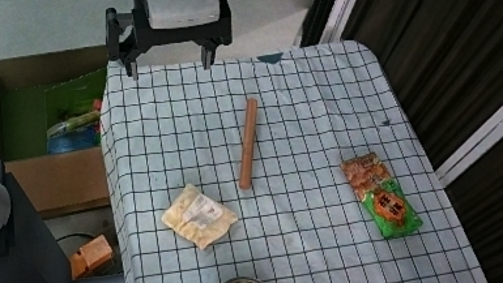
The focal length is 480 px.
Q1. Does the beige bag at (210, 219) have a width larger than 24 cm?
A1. No.

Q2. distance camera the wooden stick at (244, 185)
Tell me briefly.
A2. The range from the camera to the wooden stick at (244, 185) is 105.2 cm.

